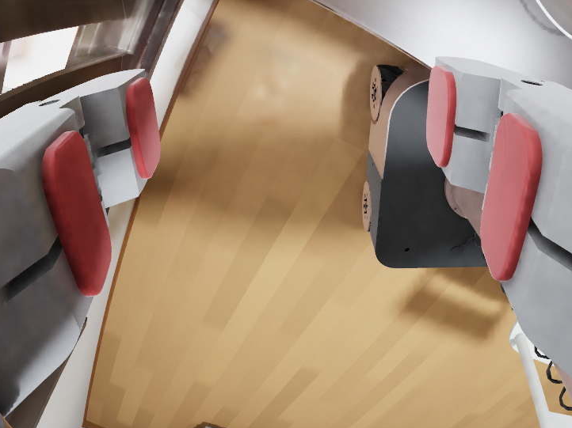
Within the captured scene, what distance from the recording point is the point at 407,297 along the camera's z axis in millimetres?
1375

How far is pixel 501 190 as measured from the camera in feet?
0.230

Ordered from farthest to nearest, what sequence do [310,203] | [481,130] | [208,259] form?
[208,259]
[310,203]
[481,130]

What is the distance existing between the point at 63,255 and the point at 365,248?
125.0 cm

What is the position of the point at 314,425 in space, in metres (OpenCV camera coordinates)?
(0.142, 1.036, 1.801)

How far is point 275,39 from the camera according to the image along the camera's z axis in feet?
3.186

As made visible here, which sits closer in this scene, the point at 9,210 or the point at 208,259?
the point at 9,210

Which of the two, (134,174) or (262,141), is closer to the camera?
(134,174)

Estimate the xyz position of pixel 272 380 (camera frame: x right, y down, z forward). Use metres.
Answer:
(-0.056, 0.704, 1.620)

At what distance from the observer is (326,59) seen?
0.994m

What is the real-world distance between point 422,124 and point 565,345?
2.712ft

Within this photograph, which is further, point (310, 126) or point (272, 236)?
point (272, 236)

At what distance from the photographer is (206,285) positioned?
1.369 metres

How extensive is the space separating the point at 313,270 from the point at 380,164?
1.772 feet

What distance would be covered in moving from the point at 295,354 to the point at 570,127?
1.589m

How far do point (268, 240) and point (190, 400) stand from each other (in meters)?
0.997

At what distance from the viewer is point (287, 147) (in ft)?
3.667

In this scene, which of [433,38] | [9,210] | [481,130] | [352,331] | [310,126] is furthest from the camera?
[352,331]

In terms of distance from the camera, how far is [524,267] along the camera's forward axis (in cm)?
6.2

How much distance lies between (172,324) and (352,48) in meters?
1.157

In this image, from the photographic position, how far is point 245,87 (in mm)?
1036

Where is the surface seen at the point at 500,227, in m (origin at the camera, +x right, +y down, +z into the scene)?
(0.041, 0.002, 0.070)

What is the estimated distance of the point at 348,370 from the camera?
157.8cm
